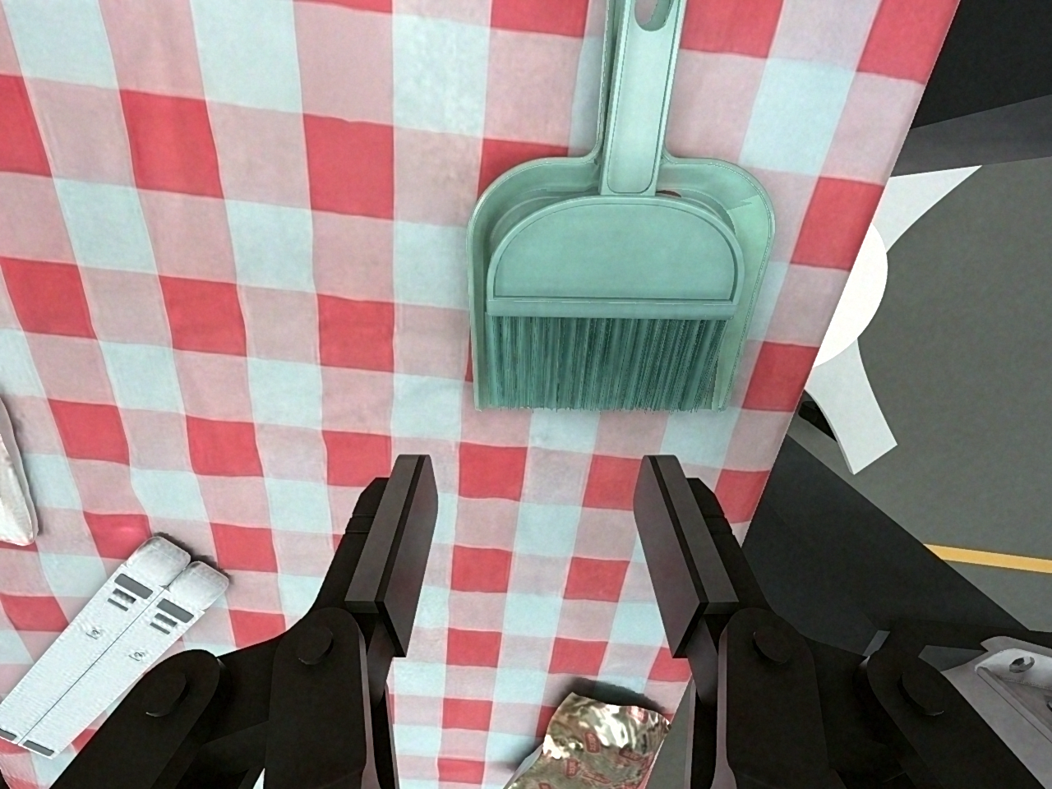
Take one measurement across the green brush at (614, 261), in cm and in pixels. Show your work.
Real span ≈ 15.5 cm
Endpoints: (614, 59), (614, 410)
Span in the image = 410 − 59 = 351 px
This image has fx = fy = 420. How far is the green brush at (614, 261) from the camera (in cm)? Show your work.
Depth = focal length × real span / span in the image = 420 × 15.5 / 351 = 18.5 cm
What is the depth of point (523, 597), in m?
0.303
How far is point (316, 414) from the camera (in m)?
0.246
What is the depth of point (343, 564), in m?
0.079
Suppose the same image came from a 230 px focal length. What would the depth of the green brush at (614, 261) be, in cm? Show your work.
Depth = focal length × real span / span in the image = 230 × 15.5 / 351 = 10.2 cm
